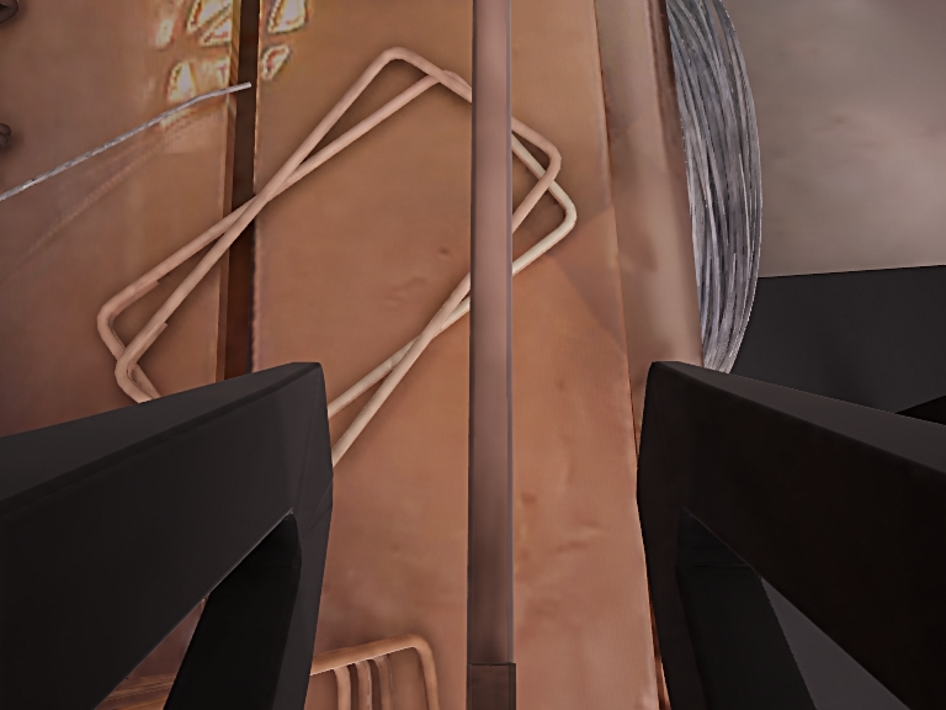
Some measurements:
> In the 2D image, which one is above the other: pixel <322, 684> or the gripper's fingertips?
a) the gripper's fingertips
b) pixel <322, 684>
a
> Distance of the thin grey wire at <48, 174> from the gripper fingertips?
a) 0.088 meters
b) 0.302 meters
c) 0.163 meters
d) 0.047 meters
b
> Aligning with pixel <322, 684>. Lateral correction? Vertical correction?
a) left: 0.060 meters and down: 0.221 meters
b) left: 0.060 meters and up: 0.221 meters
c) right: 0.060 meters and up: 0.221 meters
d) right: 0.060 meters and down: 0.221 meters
a
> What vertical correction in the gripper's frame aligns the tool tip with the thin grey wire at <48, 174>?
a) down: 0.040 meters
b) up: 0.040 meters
a
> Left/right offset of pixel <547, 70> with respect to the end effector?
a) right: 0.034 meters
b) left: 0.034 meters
a
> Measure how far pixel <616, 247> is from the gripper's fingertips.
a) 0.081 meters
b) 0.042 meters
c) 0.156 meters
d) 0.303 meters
d
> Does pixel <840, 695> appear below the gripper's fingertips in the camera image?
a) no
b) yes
b
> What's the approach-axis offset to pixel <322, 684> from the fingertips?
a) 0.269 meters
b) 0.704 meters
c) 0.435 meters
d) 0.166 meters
d
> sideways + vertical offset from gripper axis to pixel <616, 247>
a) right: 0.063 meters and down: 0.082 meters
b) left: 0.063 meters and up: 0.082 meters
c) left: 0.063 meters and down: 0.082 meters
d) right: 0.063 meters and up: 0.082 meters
a
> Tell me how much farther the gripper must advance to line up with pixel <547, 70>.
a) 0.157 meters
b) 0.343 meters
b
